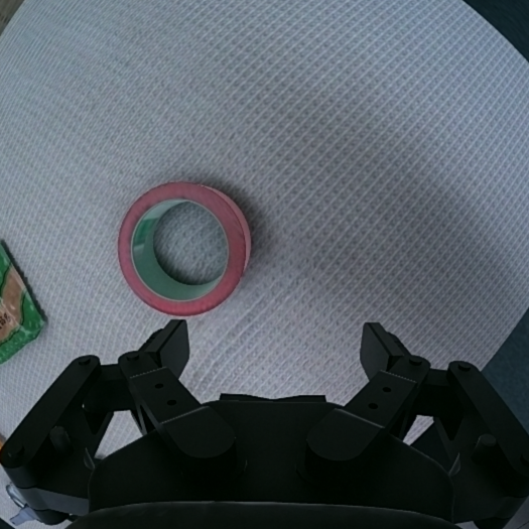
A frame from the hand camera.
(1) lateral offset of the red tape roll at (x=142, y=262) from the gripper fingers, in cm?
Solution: The left/right gap between the gripper fingers and the red tape roll at (x=142, y=262) measures 11.3 centimetres to the left.
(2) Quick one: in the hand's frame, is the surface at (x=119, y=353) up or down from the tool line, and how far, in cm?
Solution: For the arm to point straight at the surface at (x=119, y=353), its up/down shift in gripper coordinates is 8.4 centimetres down.
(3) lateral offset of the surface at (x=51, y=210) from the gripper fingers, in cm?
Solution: The left/right gap between the gripper fingers and the surface at (x=51, y=210) measures 23.5 centimetres to the left.
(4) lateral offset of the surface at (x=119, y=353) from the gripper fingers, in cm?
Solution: The left/right gap between the gripper fingers and the surface at (x=119, y=353) measures 17.1 centimetres to the left.
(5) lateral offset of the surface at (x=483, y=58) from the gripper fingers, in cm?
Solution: The left/right gap between the gripper fingers and the surface at (x=483, y=58) measures 22.0 centimetres to the right.
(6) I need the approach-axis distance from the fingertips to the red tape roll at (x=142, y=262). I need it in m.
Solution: Moving straight along its axis, the tool tip reaches the level of the red tape roll at (x=142, y=262) after 0.099 metres.
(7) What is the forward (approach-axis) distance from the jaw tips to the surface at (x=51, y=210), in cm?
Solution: The surface at (x=51, y=210) lies ahead of the gripper tips, along the gripper axis, by 12.8 centimetres.
